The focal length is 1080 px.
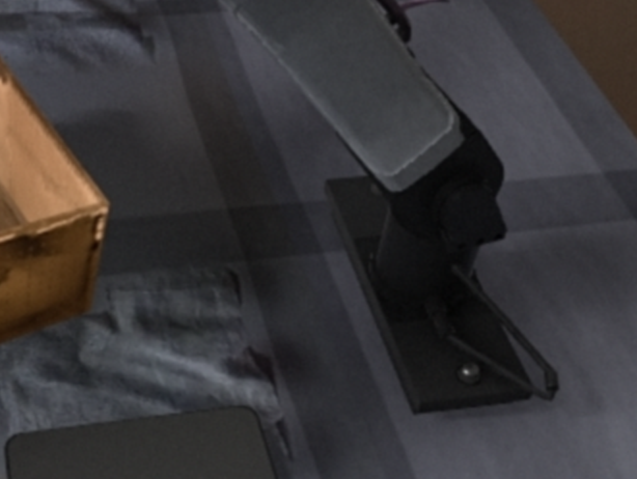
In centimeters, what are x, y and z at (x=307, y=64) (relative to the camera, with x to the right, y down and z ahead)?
(-0.6, -8.4, 53.0)

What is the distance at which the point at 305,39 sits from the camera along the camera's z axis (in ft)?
1.700

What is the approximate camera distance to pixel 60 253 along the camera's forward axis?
0.636 metres

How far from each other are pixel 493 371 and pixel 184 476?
204mm

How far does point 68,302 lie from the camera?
2.239 ft

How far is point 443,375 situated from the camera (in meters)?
0.675

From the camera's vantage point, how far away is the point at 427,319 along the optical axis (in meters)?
0.709

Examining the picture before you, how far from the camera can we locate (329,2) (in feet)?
1.672

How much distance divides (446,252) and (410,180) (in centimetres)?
8.5

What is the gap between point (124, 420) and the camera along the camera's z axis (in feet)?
2.083

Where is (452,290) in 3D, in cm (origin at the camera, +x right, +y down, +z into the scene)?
(8.5, 3.3, 71.0)

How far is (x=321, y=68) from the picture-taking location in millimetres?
535

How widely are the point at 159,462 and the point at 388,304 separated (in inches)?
7.49

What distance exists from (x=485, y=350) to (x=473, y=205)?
111 millimetres

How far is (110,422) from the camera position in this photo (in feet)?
2.075

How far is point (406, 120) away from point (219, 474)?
0.225 metres

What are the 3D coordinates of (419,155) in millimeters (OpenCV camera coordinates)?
(54, -45, 600)
